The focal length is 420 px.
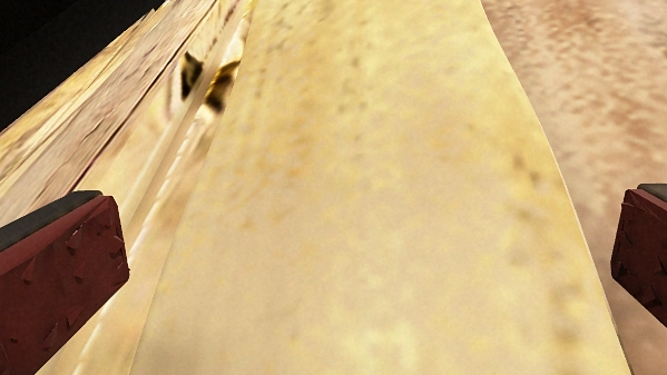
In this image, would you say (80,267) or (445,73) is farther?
(445,73)

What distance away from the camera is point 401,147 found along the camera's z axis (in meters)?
0.094

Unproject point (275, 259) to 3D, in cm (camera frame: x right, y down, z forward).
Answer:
(-1.2, 1.5, 8.7)

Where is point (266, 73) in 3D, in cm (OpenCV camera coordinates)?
(-2.1, -3.6, 13.1)

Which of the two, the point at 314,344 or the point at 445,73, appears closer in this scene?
the point at 314,344

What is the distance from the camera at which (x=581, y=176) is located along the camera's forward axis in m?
0.109

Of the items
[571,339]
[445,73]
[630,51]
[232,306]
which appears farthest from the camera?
[630,51]

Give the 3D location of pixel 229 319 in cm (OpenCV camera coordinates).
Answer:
(-1.9, 2.5, 8.1)

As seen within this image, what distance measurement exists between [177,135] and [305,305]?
146 millimetres

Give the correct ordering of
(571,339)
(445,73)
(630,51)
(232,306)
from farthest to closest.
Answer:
(630,51) → (445,73) → (232,306) → (571,339)

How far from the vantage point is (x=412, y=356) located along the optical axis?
67mm

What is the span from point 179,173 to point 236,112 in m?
0.066

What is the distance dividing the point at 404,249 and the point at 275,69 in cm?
7.9

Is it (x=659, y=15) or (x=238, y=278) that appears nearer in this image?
(x=238, y=278)

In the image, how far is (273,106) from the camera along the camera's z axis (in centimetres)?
12.0

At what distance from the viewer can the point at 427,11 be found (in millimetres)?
123

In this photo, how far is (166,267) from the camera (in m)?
0.095

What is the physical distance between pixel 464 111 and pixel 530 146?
1.7 cm

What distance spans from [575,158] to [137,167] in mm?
161

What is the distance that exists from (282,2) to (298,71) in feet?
0.159

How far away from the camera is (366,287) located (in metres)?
0.076

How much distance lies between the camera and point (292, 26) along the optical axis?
0.474 ft

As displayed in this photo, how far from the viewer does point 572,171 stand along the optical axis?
11.0cm
